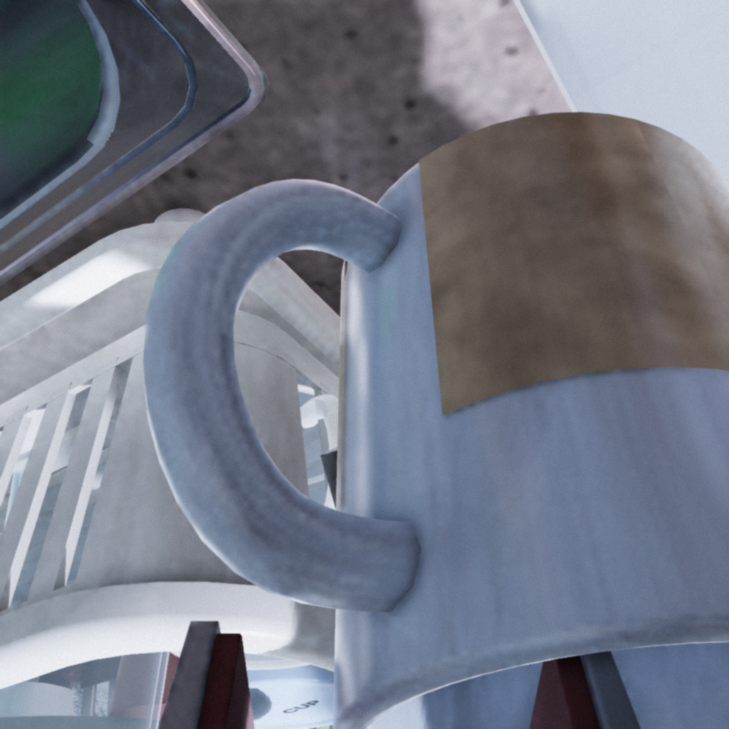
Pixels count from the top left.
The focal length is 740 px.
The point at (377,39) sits 22.1 centimetres from the camera.
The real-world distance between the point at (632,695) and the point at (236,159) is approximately 19.7 centimetres.
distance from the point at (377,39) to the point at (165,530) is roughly 15.2 centimetres
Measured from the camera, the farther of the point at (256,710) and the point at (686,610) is the point at (256,710).
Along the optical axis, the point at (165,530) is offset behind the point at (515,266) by 8.2 centimetres.
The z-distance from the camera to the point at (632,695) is 13.2 centimetres.
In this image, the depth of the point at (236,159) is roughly 25.1 centimetres.
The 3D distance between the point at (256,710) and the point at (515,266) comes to 27.2 centimetres.
